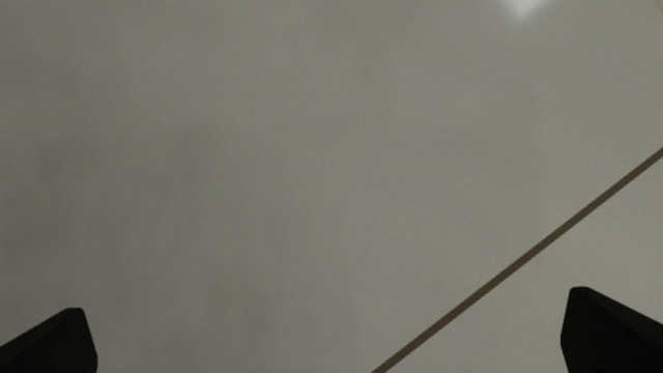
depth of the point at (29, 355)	9.1 cm.
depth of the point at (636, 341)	8.8 cm.
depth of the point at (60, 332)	10.1 cm.
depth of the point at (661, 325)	9.0 cm.
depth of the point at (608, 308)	9.8 cm.
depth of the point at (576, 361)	10.9 cm.
